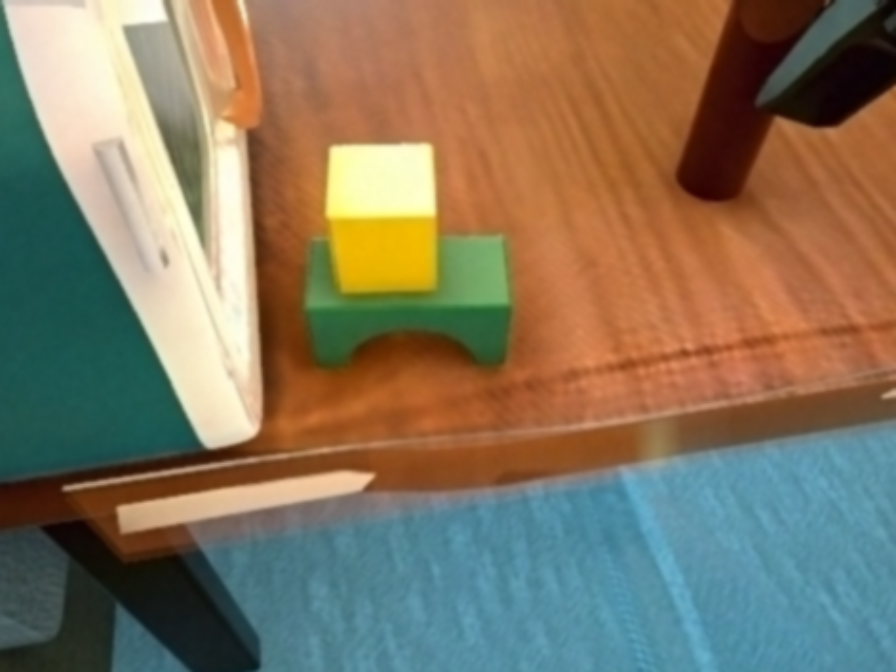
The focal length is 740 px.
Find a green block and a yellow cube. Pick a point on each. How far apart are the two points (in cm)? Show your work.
Green block: pixel (484, 271), depth ≈ 22.3 cm
Yellow cube: pixel (387, 250), depth ≈ 20.3 cm
Difference across the image ≈ 2.8 cm
Depth difference = 22.3 - 20.3 = 2.0 cm
Straight-line distance = √(difference across the image² + depth difference²) = √(2.8² + 2.0²) = 3.4 cm
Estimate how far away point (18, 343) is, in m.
0.15
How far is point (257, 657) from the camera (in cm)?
43.0
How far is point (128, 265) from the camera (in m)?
0.14
